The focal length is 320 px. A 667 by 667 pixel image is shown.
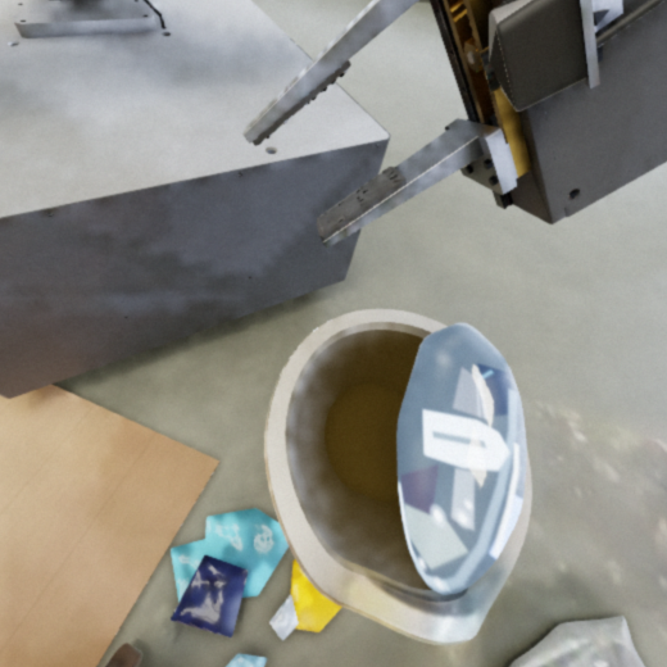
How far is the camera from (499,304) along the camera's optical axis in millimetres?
694

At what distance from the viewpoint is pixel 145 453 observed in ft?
1.47

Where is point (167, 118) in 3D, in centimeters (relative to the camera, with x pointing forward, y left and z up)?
(31.8, 18.2, 23.5)

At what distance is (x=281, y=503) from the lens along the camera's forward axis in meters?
0.27

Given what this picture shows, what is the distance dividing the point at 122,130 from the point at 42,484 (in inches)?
17.87

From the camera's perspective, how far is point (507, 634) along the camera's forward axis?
1.446 feet

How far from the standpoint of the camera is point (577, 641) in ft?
1.42

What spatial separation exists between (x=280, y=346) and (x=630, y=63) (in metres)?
0.51

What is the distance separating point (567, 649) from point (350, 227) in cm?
56.4

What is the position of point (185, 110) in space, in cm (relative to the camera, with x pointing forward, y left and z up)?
(32.9, 16.7, 25.2)

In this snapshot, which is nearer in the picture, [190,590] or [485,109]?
[485,109]

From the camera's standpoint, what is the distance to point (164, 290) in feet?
1.25

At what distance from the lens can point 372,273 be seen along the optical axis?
0.68m

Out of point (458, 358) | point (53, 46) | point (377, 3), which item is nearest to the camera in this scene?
point (377, 3)

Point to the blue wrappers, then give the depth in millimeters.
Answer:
(228, 566), 392 millimeters

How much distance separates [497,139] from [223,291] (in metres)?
0.39

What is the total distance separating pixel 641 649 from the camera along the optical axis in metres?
0.46

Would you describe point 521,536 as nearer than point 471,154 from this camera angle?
No
